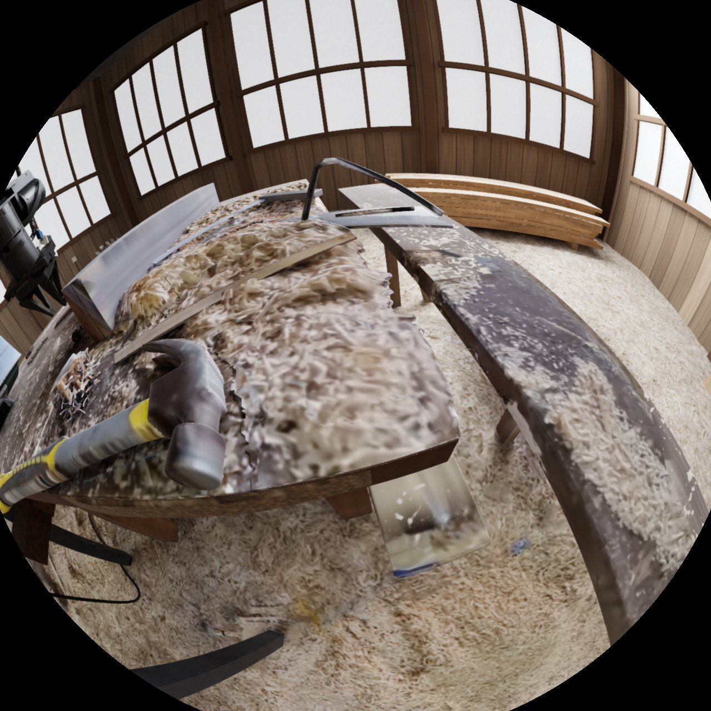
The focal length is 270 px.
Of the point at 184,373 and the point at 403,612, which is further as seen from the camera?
the point at 403,612

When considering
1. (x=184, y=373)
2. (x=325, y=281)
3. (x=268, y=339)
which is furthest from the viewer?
(x=325, y=281)

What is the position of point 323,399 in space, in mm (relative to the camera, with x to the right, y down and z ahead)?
(-18, 24, 147)

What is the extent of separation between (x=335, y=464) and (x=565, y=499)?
274mm

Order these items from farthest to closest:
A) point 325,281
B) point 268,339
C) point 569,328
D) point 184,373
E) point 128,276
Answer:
1. point 569,328
2. point 128,276
3. point 325,281
4. point 268,339
5. point 184,373

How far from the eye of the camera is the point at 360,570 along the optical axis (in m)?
0.481

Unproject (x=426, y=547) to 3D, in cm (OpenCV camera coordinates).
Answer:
(6.7, 18.0, 20.0)

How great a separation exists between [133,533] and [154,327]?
992 millimetres

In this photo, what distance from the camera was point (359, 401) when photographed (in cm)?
14.3

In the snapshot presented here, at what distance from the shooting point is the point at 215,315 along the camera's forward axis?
0.218 m

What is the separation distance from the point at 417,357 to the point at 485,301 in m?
0.301

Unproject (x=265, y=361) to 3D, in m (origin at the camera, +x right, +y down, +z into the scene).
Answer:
(-0.061, 0.004, 0.173)

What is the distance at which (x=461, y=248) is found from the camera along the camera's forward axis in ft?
1.745

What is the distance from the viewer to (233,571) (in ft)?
1.680

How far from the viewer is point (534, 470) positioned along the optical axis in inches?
21.58

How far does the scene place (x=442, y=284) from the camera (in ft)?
1.424

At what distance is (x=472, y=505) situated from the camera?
0.725ft

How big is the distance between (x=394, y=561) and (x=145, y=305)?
384 millimetres

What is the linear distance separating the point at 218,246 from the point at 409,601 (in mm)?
790

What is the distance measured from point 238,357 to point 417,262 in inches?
16.51

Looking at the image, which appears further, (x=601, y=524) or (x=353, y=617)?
(x=353, y=617)

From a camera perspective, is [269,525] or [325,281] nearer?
[325,281]

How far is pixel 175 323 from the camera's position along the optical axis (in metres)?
0.218
